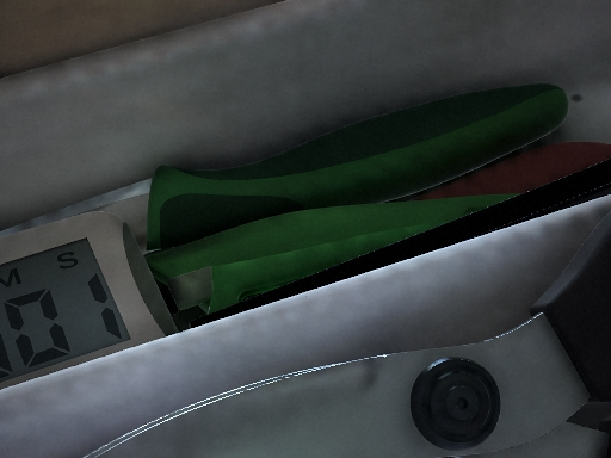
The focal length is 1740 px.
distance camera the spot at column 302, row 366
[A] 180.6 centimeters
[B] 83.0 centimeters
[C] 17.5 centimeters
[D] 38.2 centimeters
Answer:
D
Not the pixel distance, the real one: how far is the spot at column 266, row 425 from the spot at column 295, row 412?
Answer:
0.7 centimeters
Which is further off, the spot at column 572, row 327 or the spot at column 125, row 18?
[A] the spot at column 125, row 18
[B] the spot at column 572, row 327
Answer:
A
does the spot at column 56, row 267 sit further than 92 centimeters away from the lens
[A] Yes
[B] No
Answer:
B
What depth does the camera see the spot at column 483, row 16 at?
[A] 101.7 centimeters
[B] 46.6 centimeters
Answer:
B
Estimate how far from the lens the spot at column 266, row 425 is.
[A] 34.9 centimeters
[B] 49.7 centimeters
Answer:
A
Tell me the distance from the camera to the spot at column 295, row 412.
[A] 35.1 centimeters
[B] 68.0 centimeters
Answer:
A
